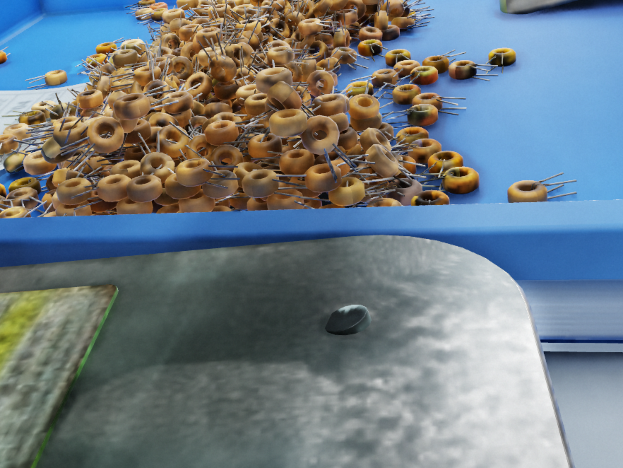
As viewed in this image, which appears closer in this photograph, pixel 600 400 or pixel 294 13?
pixel 600 400

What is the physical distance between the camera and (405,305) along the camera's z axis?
0.428 feet

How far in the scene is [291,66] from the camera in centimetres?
34.3

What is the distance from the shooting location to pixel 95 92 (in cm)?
33.9

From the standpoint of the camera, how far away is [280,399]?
0.115 meters

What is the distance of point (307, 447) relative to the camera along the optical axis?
107mm

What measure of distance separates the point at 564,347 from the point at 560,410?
18 mm

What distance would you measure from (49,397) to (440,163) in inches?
6.51

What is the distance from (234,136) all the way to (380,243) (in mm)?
131

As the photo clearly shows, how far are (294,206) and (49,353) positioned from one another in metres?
0.121

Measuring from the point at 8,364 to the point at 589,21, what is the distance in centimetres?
31.4

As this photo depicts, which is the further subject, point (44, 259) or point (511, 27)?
point (511, 27)

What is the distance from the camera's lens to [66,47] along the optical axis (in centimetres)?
45.6

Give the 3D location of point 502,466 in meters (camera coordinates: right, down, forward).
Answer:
(0.020, 0.024, 0.100)

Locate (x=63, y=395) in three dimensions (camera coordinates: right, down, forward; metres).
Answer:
(-0.032, 0.021, 0.120)

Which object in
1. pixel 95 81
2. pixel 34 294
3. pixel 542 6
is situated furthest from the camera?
pixel 542 6

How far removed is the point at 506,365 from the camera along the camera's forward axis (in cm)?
11.6

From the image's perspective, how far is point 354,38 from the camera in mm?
392

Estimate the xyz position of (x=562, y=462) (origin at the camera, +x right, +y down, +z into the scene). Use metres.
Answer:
(0.026, 0.023, 0.100)

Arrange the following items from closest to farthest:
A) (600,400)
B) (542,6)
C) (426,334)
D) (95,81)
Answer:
(426,334), (600,400), (95,81), (542,6)

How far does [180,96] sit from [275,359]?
0.191 metres

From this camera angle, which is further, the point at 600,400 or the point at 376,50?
the point at 376,50

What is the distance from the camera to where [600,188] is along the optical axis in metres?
0.250
